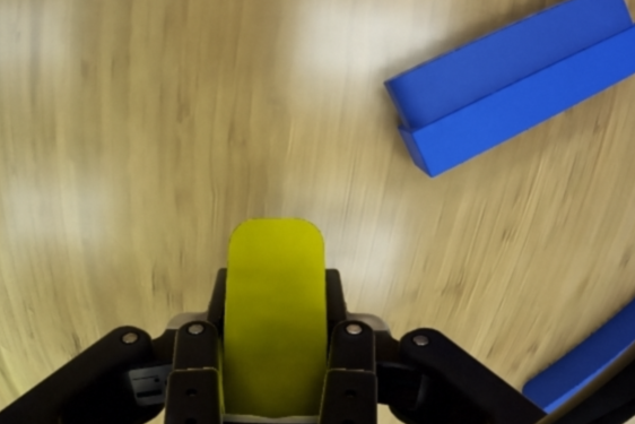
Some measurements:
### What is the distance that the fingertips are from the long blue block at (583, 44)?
approximately 16.1 cm

